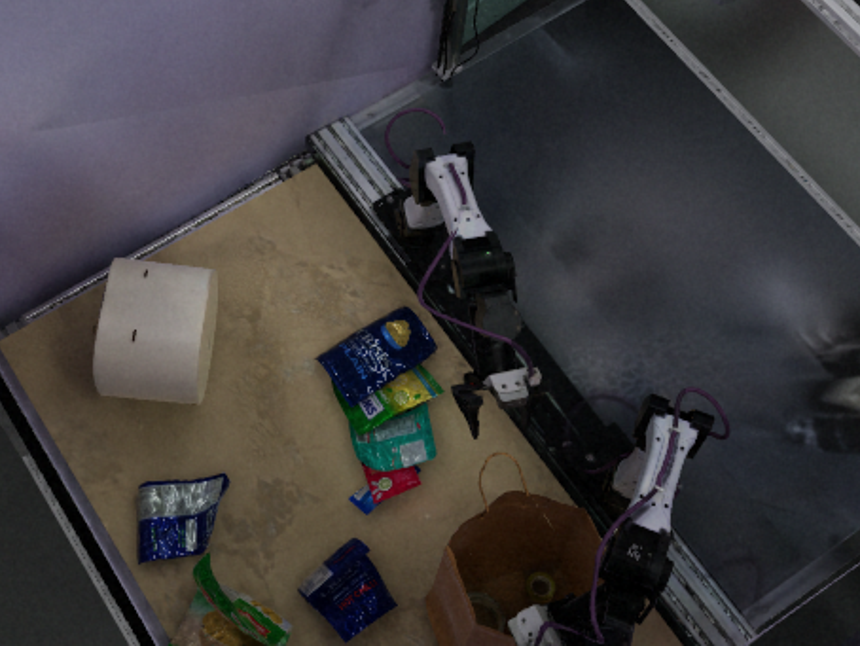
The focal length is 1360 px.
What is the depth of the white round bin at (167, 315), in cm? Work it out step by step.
Physical size ≈ 23.4 cm
Opposite edges: (145, 399), (161, 263)
Size in pixels = sqrt((161 - 145)^2 + (399 - 263)^2) = 137 px
Distance = focal length * physical size / size in pixels = 1360 * 23.4 / 137 = 232.3 cm
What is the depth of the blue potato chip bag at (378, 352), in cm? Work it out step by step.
Physical size ≈ 20.1 cm
Opposite edges: (333, 382), (424, 324)
Size in pixels = sqrt((424 - 333)^2 + (382 - 324)^2) = 108 px
Distance = focal length * physical size / size in pixels = 1360 * 20.1 / 108 = 253.1 cm
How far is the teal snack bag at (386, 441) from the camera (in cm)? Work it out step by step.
Physical size ≈ 13.7 cm
Opposite edges: (354, 449), (431, 432)
Size in pixels = sqrt((431 - 354)^2 + (449 - 432)^2) = 79 px
Distance = focal length * physical size / size in pixels = 1360 * 13.7 / 79 = 235.8 cm
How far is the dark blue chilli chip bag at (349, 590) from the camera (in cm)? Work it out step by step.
Physical size ≈ 12.7 cm
Opposite edges: (325, 561), (376, 621)
Size in pixels = sqrt((376 - 325)^2 + (621 - 561)^2) = 79 px
Distance = focal length * physical size / size in pixels = 1360 * 12.7 / 79 = 218.6 cm
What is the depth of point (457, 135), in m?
2.675
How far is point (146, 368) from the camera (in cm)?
224.7
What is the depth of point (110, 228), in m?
2.516
